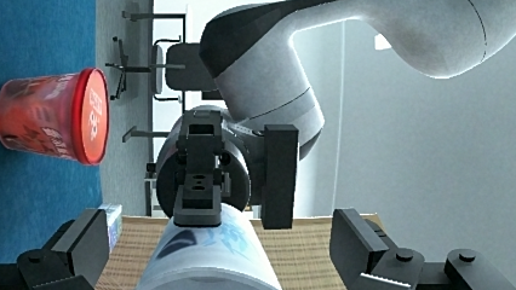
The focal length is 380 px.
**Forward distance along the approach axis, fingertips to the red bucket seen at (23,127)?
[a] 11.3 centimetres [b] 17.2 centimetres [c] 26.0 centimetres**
c

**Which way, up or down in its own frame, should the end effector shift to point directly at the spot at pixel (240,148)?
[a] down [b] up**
a

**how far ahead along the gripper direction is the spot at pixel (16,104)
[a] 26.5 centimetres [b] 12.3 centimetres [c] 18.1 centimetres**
a

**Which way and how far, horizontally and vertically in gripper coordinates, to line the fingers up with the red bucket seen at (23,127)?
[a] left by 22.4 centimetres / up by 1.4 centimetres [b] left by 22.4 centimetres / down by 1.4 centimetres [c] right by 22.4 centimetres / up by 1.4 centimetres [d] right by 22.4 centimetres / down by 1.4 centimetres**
b

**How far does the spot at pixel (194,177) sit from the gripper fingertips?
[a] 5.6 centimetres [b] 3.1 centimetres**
a

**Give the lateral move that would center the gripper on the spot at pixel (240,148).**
right by 2.0 centimetres

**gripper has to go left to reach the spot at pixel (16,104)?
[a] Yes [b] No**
a

